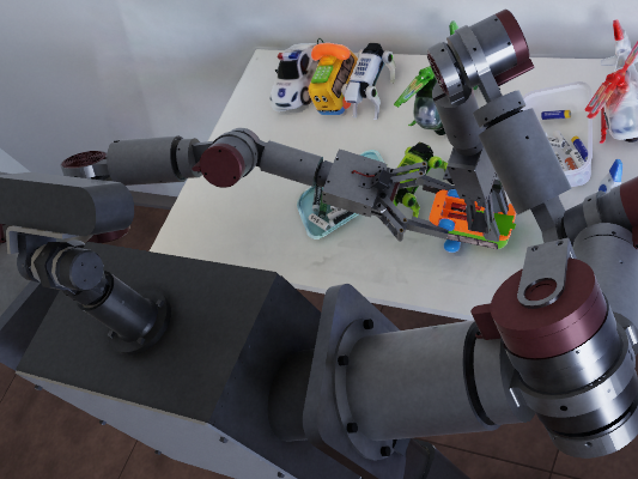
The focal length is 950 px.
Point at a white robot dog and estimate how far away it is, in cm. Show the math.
Position in the image: (369, 72)
Edge pixels: (353, 117), (383, 50)
Size in the image = √((383 − 353)² + (117 − 50)²) = 73 px
True size ≈ 13.7 cm
Depth = focal length × true size / size in the image = 950 × 13.7 / 73 = 178.3 cm
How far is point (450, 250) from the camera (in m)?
1.526
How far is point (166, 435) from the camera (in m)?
1.012
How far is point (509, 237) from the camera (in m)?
1.494
